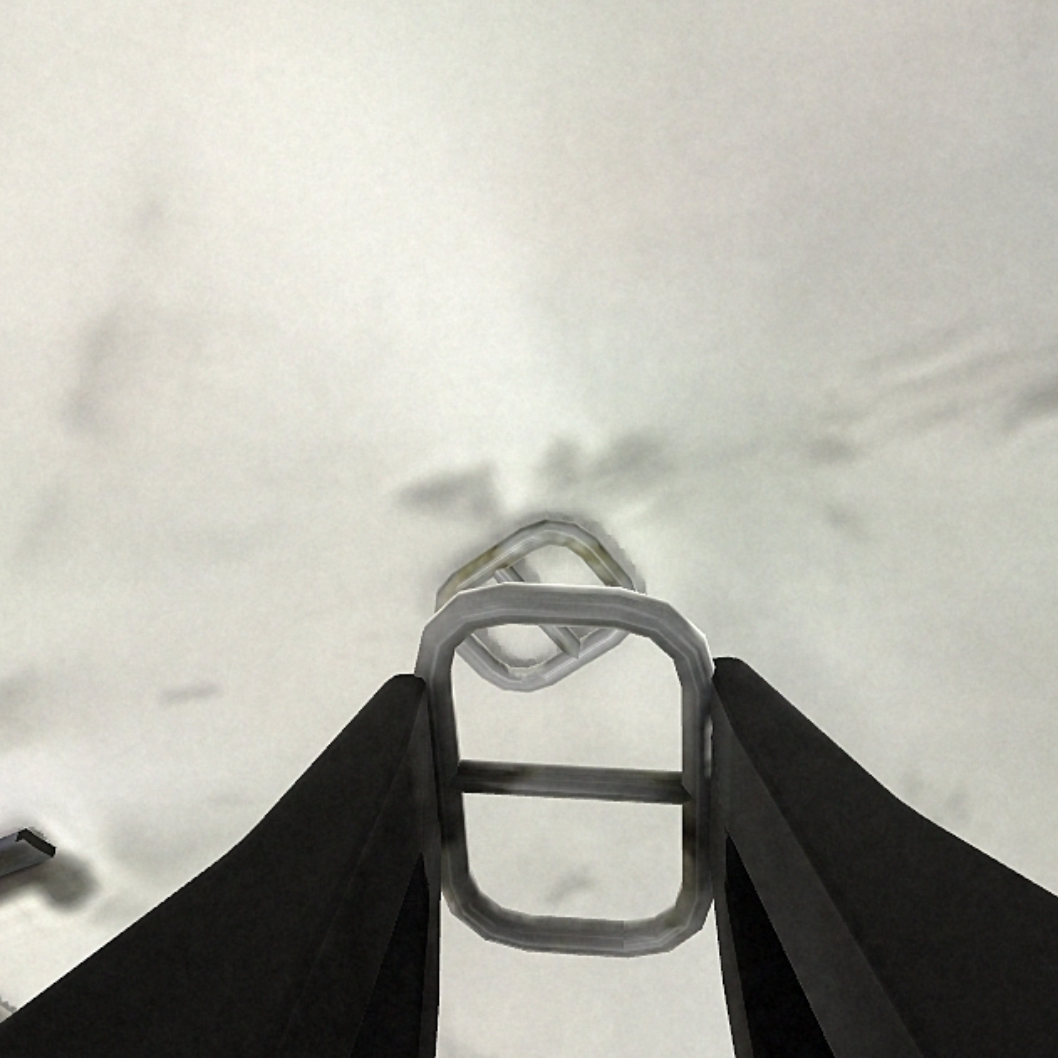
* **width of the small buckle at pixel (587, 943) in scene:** 0.9 inches.
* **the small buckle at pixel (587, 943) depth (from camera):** 4.8 inches.
